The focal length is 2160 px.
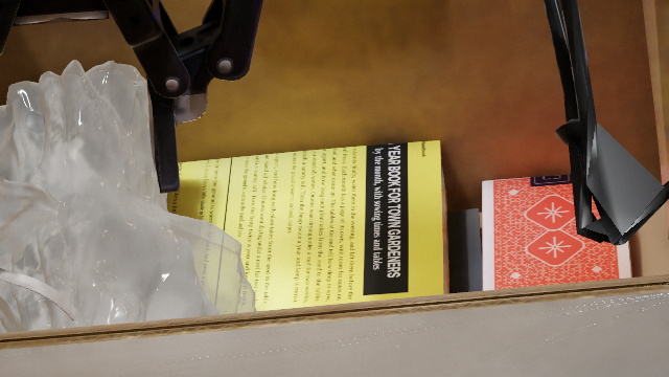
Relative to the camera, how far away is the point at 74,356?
23.03 inches

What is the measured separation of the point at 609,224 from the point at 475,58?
1.225 feet

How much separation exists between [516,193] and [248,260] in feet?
0.454

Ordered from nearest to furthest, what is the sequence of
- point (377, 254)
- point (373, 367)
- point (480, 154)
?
1. point (373, 367)
2. point (377, 254)
3. point (480, 154)

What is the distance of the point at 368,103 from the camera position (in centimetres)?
100.0

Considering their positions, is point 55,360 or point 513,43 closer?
point 55,360

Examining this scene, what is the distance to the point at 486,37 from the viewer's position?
3.197 feet

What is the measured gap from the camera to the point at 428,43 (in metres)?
0.979

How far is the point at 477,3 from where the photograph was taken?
0.964 m

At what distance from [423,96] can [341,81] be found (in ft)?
0.128

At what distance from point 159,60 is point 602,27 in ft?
1.042

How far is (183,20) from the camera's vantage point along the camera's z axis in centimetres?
97.6

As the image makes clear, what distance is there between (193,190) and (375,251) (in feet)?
0.339

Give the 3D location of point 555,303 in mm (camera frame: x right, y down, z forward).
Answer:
(58, 30, 569)

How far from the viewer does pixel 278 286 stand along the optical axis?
0.937 metres

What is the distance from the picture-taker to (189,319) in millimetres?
583

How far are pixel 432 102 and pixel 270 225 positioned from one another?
0.317 ft

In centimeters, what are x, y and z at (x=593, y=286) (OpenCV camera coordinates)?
(6.9, 2.6, 57.1)

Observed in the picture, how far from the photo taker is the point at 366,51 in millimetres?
984

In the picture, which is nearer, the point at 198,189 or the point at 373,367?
the point at 373,367

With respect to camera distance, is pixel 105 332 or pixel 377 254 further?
pixel 377 254

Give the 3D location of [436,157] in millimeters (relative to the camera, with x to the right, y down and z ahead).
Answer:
(47, -14, 999)

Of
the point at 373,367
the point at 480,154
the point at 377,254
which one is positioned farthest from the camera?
the point at 480,154
